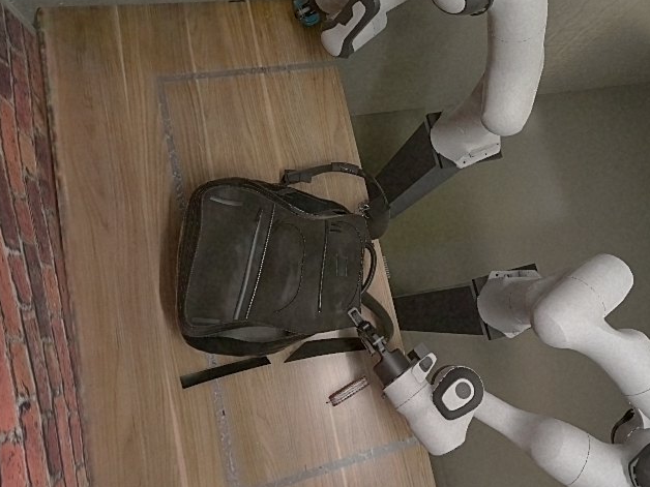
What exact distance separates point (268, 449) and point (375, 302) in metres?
0.419

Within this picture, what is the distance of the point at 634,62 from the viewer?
2.235 meters

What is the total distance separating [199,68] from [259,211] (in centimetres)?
47.8

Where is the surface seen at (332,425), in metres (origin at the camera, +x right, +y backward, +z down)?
(0.026, -1.155, 0.436)

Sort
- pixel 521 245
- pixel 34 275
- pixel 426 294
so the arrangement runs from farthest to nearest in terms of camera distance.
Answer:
pixel 521 245 → pixel 426 294 → pixel 34 275

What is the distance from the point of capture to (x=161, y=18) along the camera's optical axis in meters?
1.252

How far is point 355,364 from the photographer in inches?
46.64

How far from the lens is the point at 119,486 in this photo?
3.525 ft

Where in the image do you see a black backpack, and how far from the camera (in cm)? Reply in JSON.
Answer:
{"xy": [269, 295], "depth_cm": 105.1}

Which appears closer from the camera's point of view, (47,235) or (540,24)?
(540,24)

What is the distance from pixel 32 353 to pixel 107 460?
0.341 m

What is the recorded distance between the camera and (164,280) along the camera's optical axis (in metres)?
1.150

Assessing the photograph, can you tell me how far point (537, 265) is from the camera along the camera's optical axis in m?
2.256

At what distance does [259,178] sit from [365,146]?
110.6 centimetres

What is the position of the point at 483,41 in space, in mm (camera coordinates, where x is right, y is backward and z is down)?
(648, -1752, -822)

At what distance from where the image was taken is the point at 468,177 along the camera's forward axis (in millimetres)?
2275

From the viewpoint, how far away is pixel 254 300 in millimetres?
1055

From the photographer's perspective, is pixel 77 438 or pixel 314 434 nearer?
pixel 77 438
